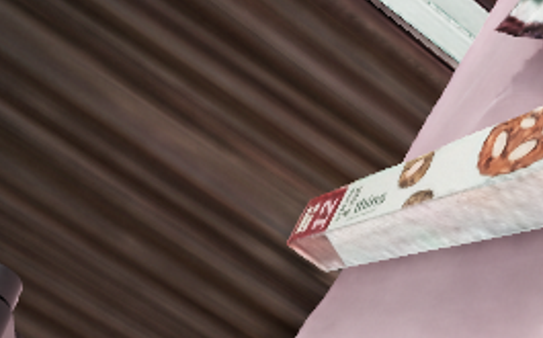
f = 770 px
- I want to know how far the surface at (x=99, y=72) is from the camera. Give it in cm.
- 63.1 centimeters
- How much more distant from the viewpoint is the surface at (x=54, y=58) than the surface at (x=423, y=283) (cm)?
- 15.8 centimeters
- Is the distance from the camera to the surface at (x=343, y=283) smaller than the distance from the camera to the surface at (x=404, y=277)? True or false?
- false
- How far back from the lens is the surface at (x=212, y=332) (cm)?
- 63.7 centimeters
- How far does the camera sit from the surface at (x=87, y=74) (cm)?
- 62.7 centimeters
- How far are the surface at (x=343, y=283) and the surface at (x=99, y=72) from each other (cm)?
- 25.7 centimeters
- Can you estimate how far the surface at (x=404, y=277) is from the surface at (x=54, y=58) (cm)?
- 32.7 centimeters
